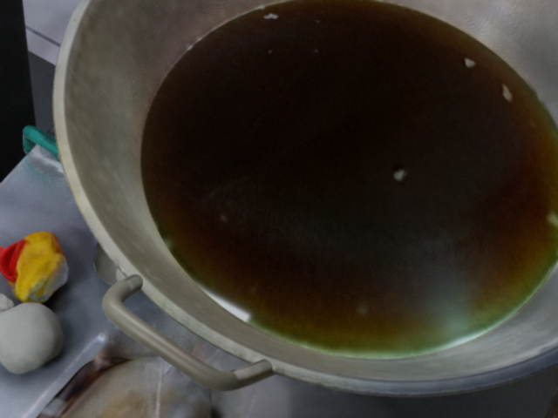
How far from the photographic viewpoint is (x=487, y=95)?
4.135 ft

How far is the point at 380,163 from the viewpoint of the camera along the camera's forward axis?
1.19 metres

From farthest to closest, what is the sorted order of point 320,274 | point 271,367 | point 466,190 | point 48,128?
point 48,128, point 466,190, point 320,274, point 271,367

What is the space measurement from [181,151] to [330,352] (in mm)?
265

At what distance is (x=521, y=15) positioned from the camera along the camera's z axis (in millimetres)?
1269

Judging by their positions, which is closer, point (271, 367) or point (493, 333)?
point (271, 367)

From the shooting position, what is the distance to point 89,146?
1.07 meters

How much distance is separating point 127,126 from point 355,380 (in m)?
0.38

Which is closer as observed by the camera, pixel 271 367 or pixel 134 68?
pixel 271 367

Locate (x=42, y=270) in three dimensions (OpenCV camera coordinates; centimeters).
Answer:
(-26.8, 7.0, 129.1)

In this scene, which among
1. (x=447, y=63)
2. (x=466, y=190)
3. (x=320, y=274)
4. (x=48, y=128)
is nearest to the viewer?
(x=320, y=274)

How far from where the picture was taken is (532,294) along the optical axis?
112.9 centimetres

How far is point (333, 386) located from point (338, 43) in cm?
47.5

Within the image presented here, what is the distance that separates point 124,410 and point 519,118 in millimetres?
533

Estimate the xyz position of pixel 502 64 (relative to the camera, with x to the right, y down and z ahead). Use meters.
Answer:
(0.253, -0.164, 1.288)

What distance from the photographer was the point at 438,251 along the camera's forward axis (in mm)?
1144

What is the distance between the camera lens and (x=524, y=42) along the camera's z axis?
127.5cm

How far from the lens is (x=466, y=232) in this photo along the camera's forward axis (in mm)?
1159

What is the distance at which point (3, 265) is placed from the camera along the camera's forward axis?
1311mm

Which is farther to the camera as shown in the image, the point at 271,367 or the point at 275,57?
the point at 275,57

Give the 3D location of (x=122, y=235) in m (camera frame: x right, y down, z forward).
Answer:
(-0.140, 0.024, 1.016)

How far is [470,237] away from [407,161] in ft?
0.35

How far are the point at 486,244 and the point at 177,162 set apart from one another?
1.069 feet
